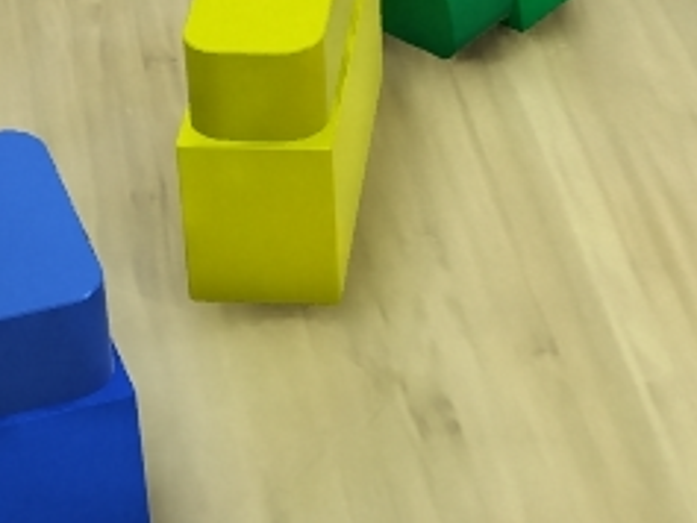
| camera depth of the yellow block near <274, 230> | 20.8 in. |
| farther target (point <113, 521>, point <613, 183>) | Point <613, 183>. |
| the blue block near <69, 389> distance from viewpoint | 17.7 in. |
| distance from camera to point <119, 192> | 22.7 in. |
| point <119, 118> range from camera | 23.7 in. |
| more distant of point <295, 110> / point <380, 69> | Point <380, 69>. |
